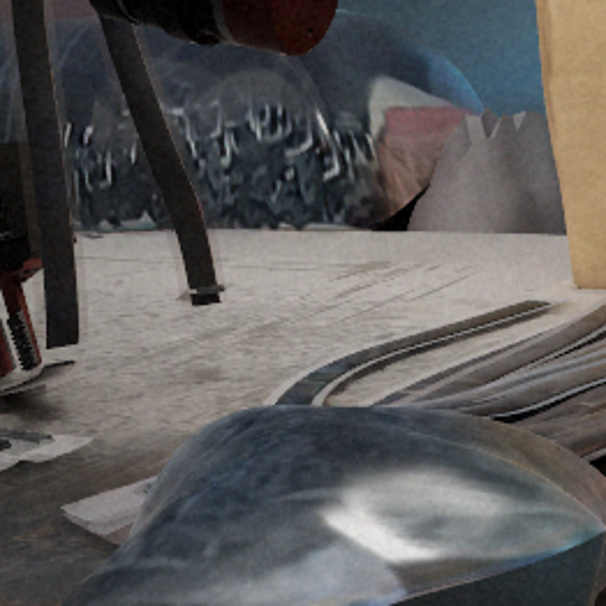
Which has more distance from the camera: point <551, 431> or point <470, 424>?
point <551, 431>

How far back from the lens is the long grey strap seen at <160, 160>?
108.0 cm

Tell me the distance from the viewpoint to point <128, 239>.
187.9 cm

Need the camera-distance difference: point <590, 244> minus point <500, 567>.
89.3 cm

Please report the distance between the lens and point <586, 139>.
135.8 cm

